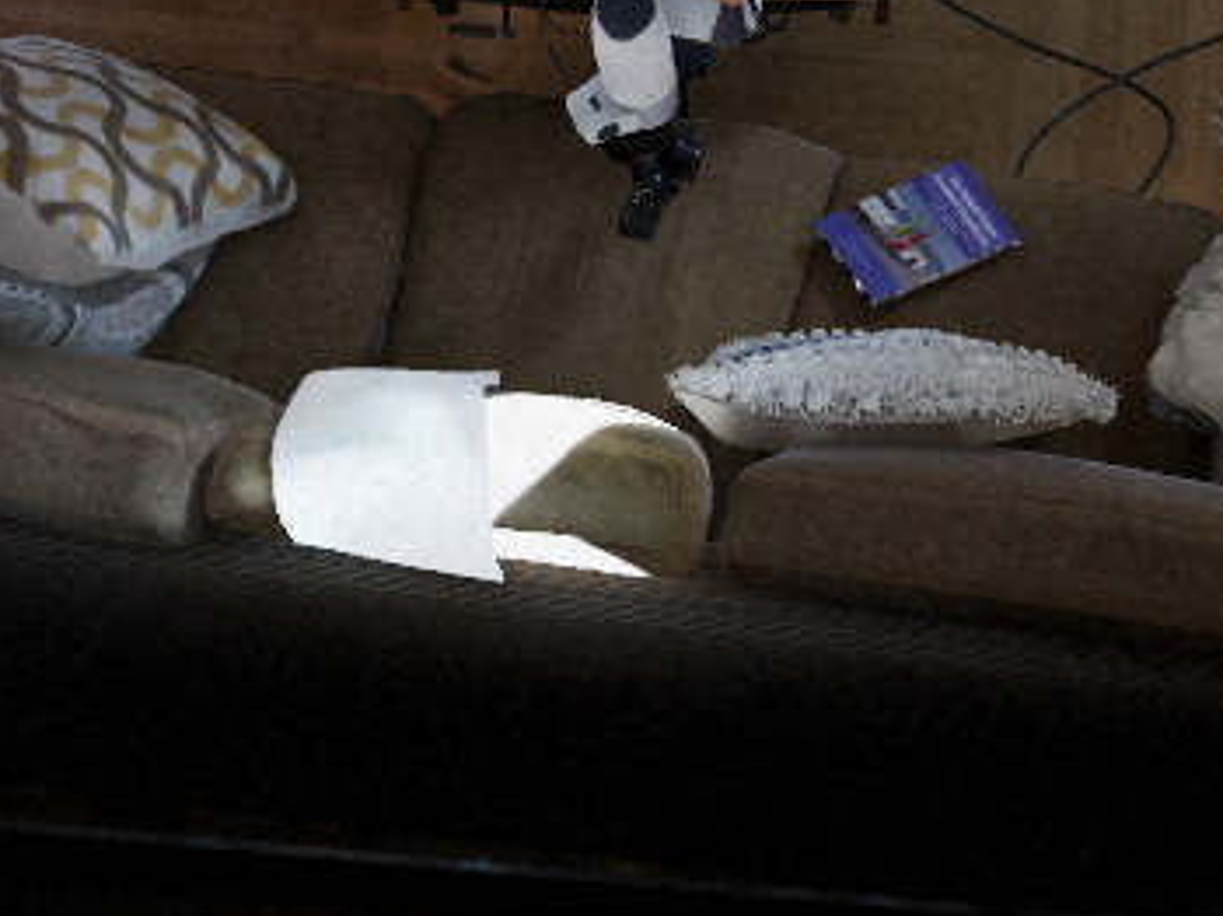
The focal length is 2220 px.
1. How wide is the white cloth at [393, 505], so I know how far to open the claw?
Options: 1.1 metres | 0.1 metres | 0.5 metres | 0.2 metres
0.2 metres
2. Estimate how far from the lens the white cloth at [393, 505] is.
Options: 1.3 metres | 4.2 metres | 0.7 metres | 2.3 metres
2.3 metres
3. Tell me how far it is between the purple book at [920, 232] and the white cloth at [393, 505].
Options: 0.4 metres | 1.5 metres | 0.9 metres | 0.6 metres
0.9 metres
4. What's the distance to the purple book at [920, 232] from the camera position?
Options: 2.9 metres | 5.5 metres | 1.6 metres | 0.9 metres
2.9 metres
